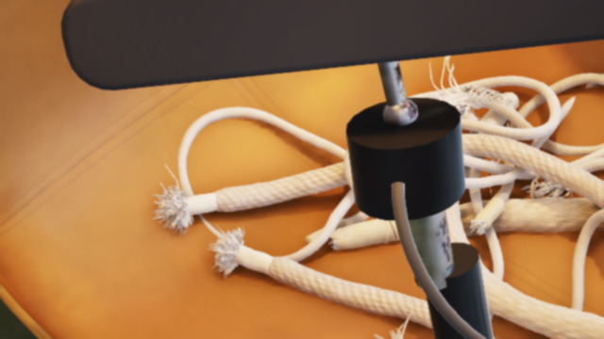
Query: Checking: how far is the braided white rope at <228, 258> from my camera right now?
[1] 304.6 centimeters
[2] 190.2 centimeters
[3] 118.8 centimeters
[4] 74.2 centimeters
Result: 3
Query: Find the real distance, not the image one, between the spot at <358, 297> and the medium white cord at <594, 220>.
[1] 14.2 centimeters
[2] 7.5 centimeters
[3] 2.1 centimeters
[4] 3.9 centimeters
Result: 1
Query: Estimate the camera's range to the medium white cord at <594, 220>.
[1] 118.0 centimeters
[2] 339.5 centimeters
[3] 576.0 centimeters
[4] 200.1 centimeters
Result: 1
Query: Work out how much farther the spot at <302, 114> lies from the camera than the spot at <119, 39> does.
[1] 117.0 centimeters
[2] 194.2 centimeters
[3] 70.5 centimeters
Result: 3
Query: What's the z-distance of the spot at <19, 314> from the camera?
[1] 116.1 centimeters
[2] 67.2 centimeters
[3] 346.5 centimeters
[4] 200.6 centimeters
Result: 1
